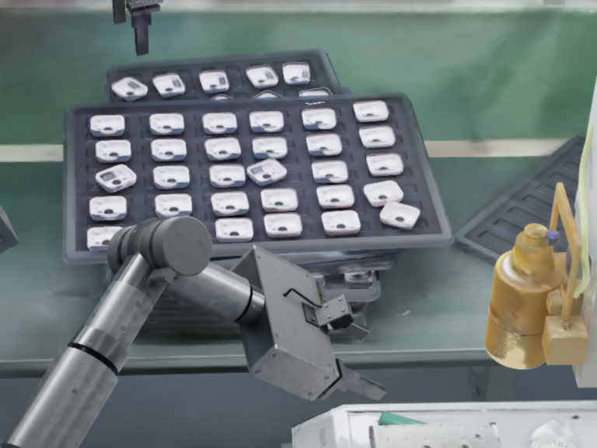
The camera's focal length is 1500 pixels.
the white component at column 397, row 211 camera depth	1.8 metres.
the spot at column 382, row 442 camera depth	1.6 metres.
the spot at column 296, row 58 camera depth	2.1 metres.
